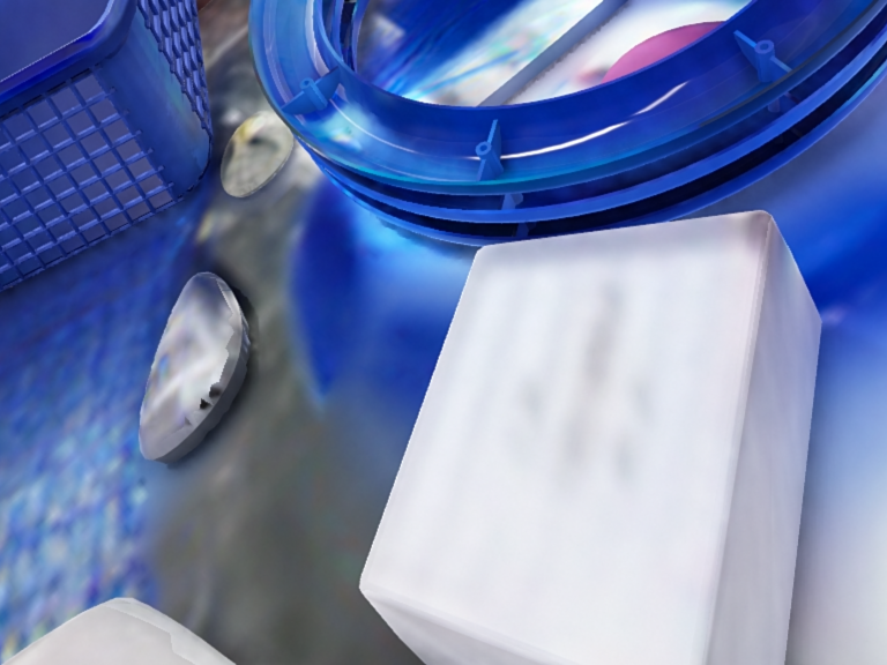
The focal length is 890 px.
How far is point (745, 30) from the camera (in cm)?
31.8
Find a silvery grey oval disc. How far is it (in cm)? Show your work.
Position in the image: (203, 390)
Endpoints: (167, 463), (227, 285)
Apparent size = √((227 - 167)² + (463 - 285)²) = 188 px
Physical size ≈ 8.5 cm
Depth = focal length × physical size / apparent size = 890 × 8.5 / 188 = 40.2 cm
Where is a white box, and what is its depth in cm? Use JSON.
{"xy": [586, 364], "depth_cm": 24.6}
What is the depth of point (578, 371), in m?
0.246
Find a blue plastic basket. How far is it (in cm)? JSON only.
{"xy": [131, 136], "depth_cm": 41.5}
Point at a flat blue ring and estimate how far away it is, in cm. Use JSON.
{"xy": [608, 139], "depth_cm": 32.9}
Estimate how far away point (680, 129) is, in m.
0.320
